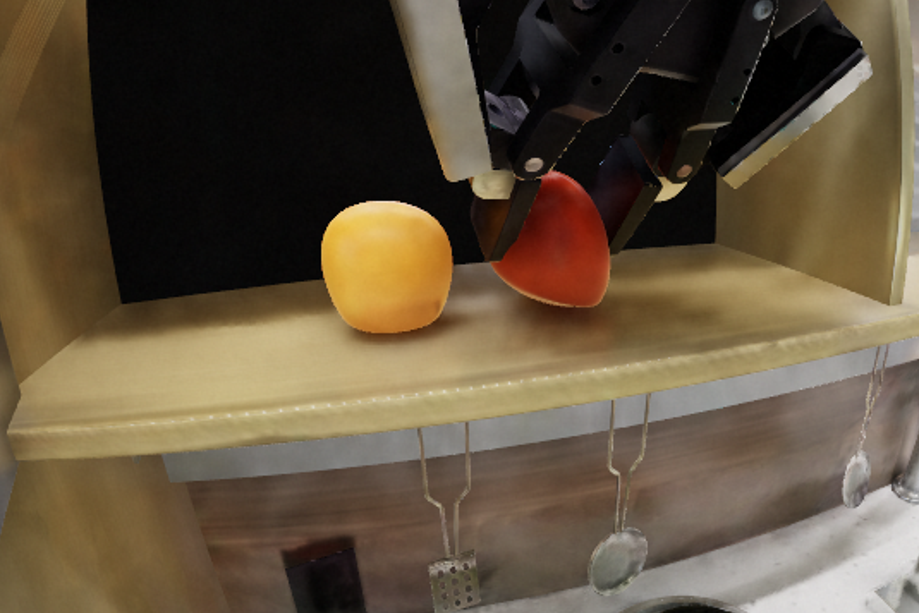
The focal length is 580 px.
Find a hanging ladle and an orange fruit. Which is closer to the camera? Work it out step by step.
Hanging ladle: at (859, 462), depth ≈ 31.6 cm
Orange fruit: at (377, 289), depth ≈ 16.0 cm
Compare the depths: 16.0 < 31.6
Answer: orange fruit
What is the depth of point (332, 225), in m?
0.169
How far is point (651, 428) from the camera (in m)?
0.341
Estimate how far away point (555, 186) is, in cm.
16.6
